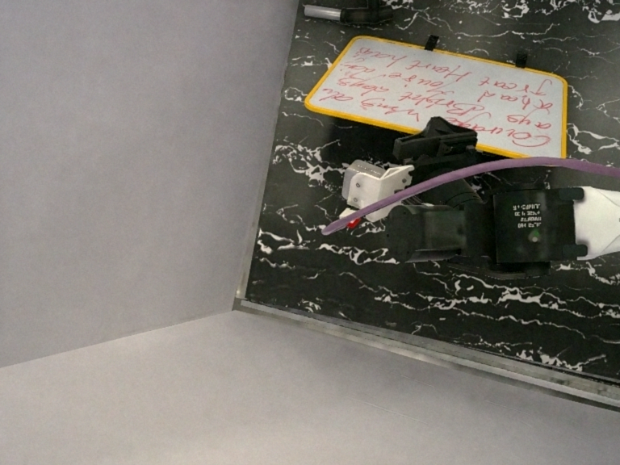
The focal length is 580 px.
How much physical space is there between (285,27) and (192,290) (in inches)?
19.14

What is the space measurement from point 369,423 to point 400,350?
45.0 cm

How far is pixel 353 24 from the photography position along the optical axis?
100.8 cm

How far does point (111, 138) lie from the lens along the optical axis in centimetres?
57.3

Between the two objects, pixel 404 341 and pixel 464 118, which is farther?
pixel 404 341

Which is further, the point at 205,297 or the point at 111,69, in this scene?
the point at 205,297

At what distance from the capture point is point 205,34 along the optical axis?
73.7 centimetres

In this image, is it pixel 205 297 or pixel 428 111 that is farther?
pixel 205 297

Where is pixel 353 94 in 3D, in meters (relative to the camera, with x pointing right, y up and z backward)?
(0.061, 0.196, -0.817)

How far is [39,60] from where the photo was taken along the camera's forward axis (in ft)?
1.489

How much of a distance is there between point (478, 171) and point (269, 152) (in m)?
0.670

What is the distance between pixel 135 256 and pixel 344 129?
47.2 cm

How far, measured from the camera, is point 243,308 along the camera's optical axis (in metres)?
1.095

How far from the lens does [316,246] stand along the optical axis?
0.997 metres

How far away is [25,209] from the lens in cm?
47.0

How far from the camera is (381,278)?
38.22 inches

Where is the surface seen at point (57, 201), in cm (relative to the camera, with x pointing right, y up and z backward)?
(-22.3, 2.7, -50.9)

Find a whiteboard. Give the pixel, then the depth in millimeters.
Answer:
(524,101), 837 millimeters
